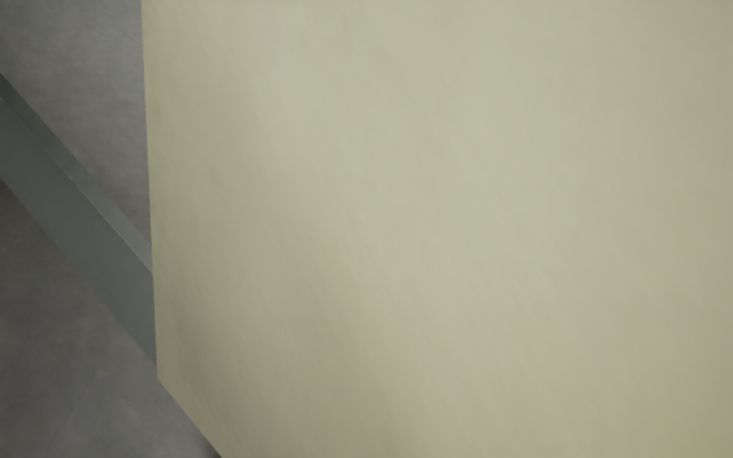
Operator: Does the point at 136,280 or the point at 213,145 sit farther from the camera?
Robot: The point at 136,280
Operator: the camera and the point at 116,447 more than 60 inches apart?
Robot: No
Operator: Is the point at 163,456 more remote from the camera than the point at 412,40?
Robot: Yes
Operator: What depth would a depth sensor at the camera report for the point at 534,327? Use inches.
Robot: 26.2 inches
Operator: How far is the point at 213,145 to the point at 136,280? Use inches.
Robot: 13.9 inches
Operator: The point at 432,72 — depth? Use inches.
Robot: 25.8 inches
